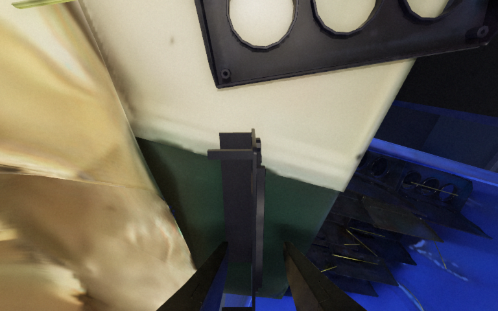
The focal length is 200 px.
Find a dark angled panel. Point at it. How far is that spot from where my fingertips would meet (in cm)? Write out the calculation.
Where the fingertips would meet: pixel (256, 245), depth ≈ 13.4 cm
Dark angled panel: pixel (467, 31), depth ≈ 12.5 cm
Ahead = object depth − fingertip depth = 12.5 − 13.4 = -0.9 cm
Right of the fingertips ≈ 13.3 cm
Down from the fingertips ≈ -13.9 cm
Straight-line distance = √(ahead² + right² + down²) = √((-0.9)² + 13.3² + (-13.9)²) = 19.3 cm
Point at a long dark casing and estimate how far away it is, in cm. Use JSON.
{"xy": [249, 190], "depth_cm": 17.0}
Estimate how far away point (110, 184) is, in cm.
8.1
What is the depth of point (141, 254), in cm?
18.3
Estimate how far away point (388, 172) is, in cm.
38.2
